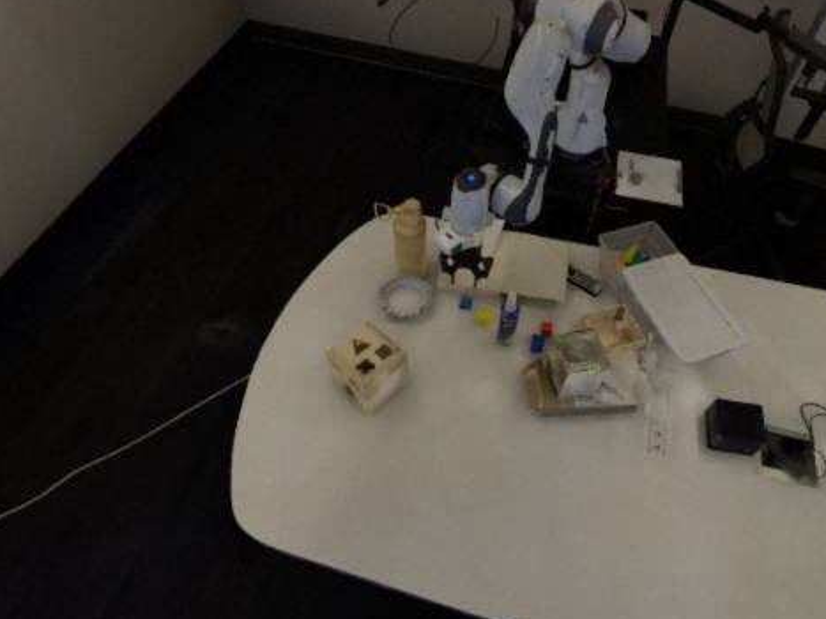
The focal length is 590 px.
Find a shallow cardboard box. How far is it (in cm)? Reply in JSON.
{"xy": [595, 402], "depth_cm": 147.5}
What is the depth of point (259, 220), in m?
2.862
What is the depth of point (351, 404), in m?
1.484
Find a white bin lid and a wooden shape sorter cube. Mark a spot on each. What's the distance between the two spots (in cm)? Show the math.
White bin lid: at (687, 312), depth ≈ 157.1 cm
Wooden shape sorter cube: at (377, 345), depth ≈ 143.2 cm
Difference in the image plane ≈ 80.7 cm
Depth difference = 157.1 - 143.2 = 13.9 cm
Straight-line distance = √(difference in the image plane² + depth difference²) = √(80.7² + 13.9²) = 81.9 cm
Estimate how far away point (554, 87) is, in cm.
126.5
